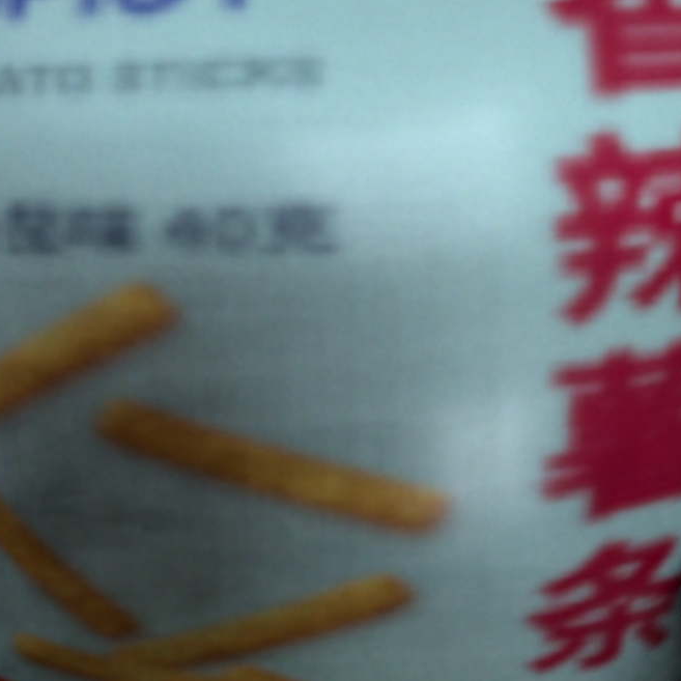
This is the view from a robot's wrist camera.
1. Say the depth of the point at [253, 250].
7.8 cm from the camera.
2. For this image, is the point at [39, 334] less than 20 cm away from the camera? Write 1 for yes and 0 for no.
1
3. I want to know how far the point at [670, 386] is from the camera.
The depth is 8.6 cm.
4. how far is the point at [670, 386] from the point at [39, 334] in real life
5.8 cm or so.
